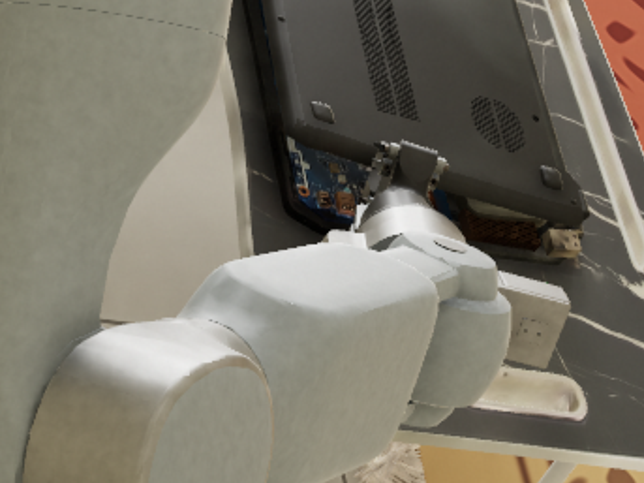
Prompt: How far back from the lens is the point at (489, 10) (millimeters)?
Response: Close to 1544 mm.

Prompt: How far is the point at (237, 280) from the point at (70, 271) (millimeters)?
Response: My estimate is 161 mm.

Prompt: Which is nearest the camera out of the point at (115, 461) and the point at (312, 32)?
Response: Should be the point at (115, 461).

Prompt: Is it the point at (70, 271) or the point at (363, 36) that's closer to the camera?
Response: Pretty sure it's the point at (70, 271).

